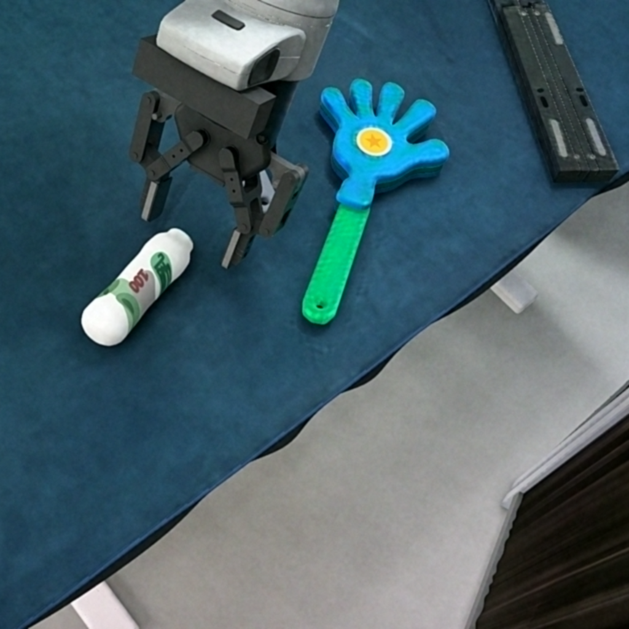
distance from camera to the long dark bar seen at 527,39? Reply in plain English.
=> From the viewpoint of this photo, the long dark bar seen at 527,39 is 0.833 meters away.
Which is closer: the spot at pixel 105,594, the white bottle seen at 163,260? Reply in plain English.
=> Of the spot at pixel 105,594 and the white bottle seen at 163,260, nearest the camera position is the white bottle seen at 163,260.
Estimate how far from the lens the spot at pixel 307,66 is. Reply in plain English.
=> The picture puts the spot at pixel 307,66 at a depth of 0.556 meters.
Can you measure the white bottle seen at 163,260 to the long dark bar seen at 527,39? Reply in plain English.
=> Taking depth into account, the white bottle seen at 163,260 and the long dark bar seen at 527,39 are 0.460 meters apart.
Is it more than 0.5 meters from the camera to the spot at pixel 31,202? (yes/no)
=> yes
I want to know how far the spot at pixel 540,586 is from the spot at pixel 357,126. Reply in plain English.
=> Straight-line distance, the spot at pixel 540,586 to the spot at pixel 357,126: 0.621 meters.
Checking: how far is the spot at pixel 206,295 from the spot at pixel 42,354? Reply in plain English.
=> Straight-line distance, the spot at pixel 206,295 to the spot at pixel 42,354: 0.135 meters.
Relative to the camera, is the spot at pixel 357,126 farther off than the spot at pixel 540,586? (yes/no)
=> no
